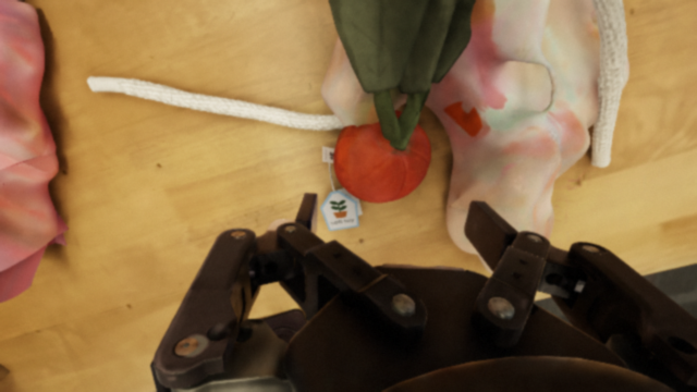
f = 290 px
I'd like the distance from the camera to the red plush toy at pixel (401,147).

209mm

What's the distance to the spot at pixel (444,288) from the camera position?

89mm

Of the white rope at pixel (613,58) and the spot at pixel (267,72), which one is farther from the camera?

the spot at pixel (267,72)

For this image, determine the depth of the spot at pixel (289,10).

223mm

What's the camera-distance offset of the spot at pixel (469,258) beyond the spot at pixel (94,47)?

88mm

